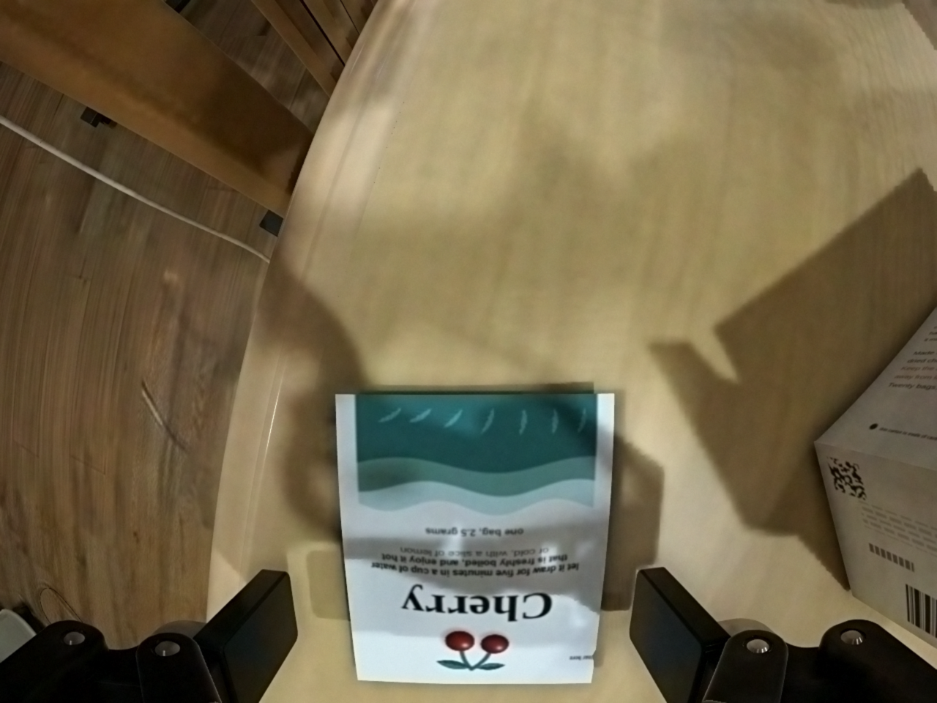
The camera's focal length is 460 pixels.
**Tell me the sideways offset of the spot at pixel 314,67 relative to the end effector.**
Left by 0.095 meters

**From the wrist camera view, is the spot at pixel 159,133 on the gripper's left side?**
Yes

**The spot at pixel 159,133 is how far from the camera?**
0.121 meters

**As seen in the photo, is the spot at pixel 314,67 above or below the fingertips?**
Above

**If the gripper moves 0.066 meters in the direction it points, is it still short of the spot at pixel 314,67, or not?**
Yes

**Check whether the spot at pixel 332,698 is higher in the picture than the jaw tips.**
No

